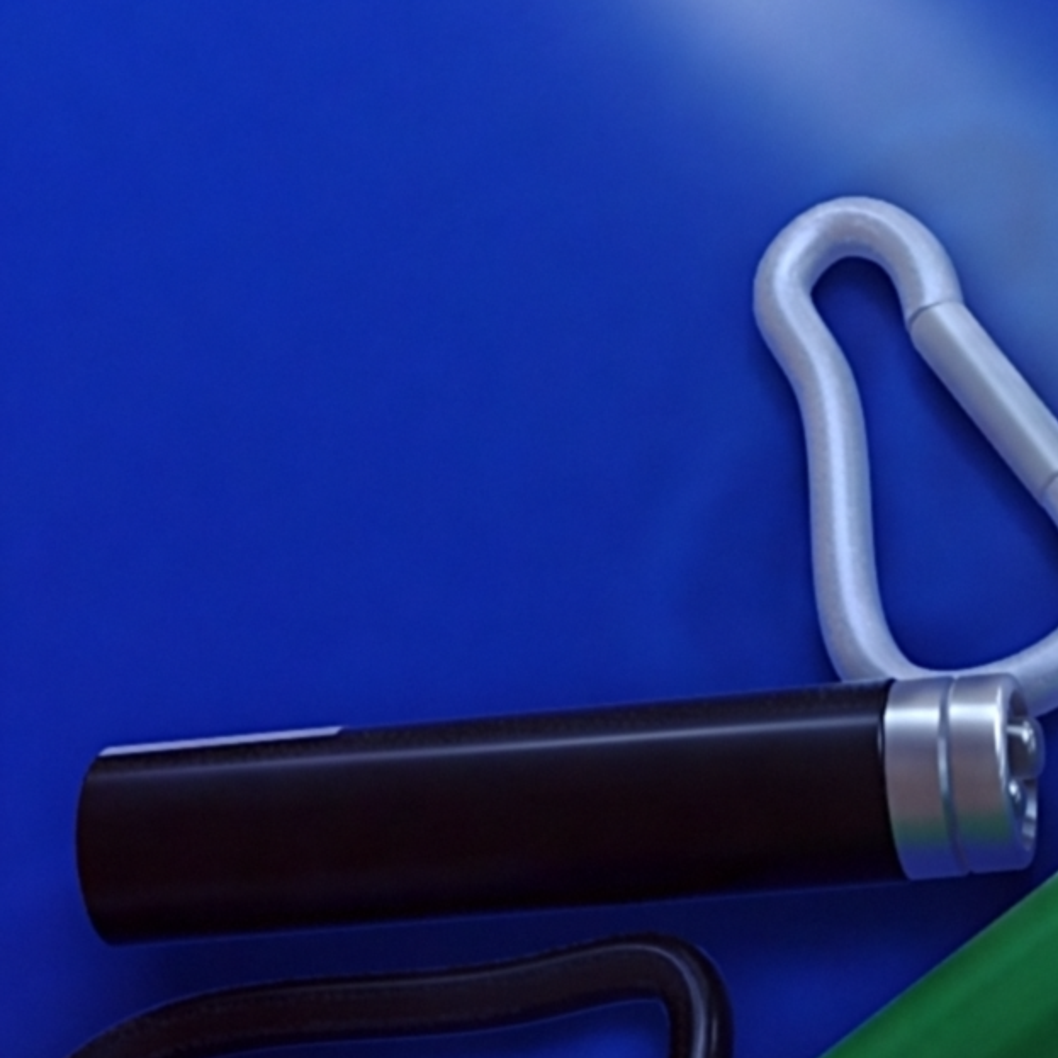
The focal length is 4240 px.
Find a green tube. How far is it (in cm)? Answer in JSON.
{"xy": [1029, 1006], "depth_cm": 24.8}
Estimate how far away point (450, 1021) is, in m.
0.269
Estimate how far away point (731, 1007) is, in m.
0.265
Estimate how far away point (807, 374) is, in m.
0.293
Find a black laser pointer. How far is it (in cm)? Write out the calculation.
Pixel: (668, 827)
Edge pixels: (75, 849), (1042, 768)
Size in the image = √((1042 - 75)² + (849 - 768)²) = 970 px
Physical size ≈ 6.2 cm
Distance from the camera = focal length × physical size / size in the image = 4240 × 6.2 / 970 = 27.1 cm
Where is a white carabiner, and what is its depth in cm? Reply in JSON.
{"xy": [955, 364], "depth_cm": 29.1}
